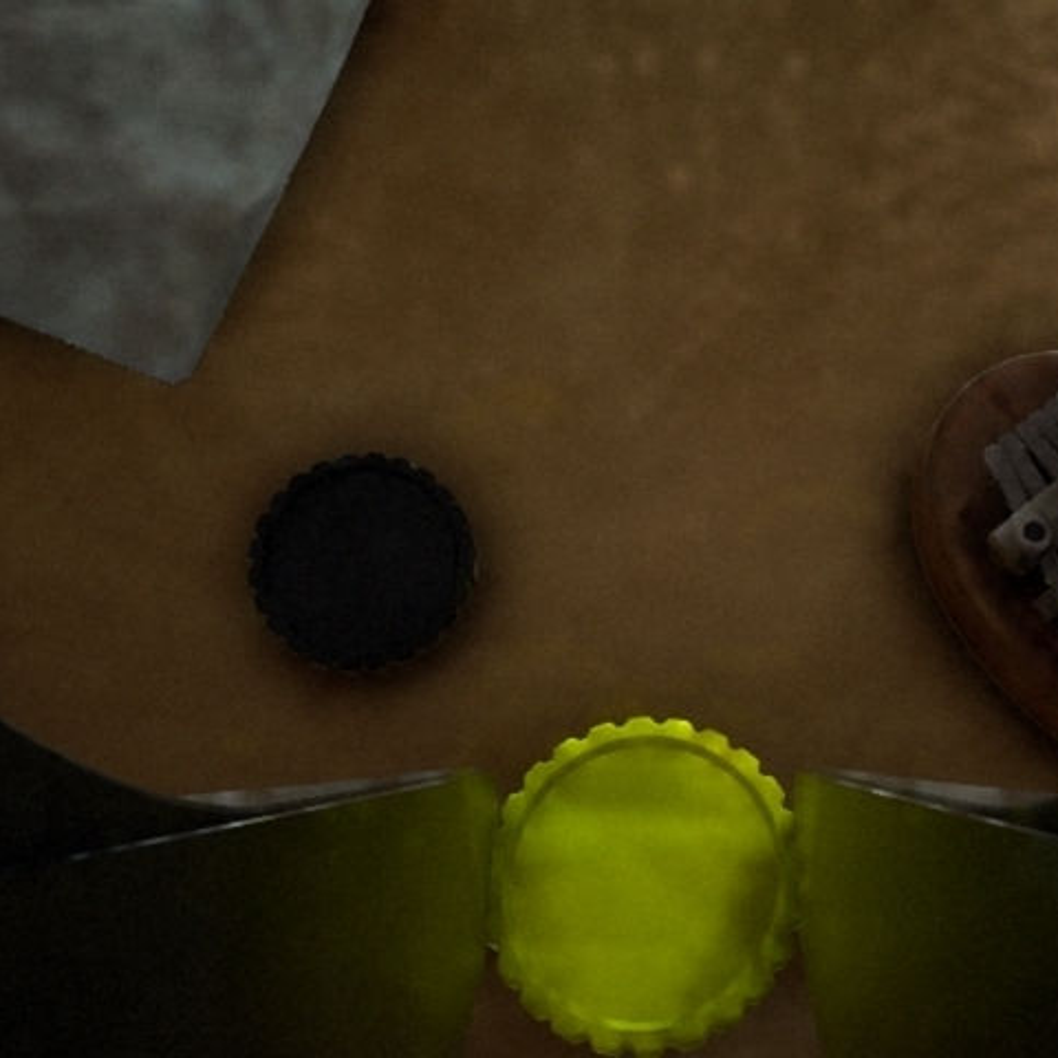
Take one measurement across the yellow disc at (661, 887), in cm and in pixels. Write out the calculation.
Actual size: about 3.1 cm
Endpoints: (491, 877), (799, 896)
Size in pixels = sqrt((799 - 491)^2 + (896 - 877)^2) = 309 px
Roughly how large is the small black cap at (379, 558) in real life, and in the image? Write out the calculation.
Actual size: about 3.2 cm
Endpoints: (253, 600), (471, 528)
Size in pixels = sqrt((471 - 253)^2 + (600 - 528)^2) = 230 px
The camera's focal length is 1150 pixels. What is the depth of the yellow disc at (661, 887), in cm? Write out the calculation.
Depth = focal length * actual size / size in pixels = 1150 * 3.1 / 309 = 11.5 cm
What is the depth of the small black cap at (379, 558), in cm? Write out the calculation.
Depth = focal length * actual size / size in pixels = 1150 * 3.2 / 230 = 16.0 cm
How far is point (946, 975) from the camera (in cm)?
6.2
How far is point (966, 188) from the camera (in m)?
0.20
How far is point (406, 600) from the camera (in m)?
0.17
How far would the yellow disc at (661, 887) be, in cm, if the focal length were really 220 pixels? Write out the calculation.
Depth = focal length * actual size / size in pixels = 220 * 3.1 / 309 = 2.2 cm
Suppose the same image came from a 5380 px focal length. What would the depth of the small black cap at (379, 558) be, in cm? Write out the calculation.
Depth = focal length * actual size / size in pixels = 5380 * 3.2 / 230 = 74.9 cm
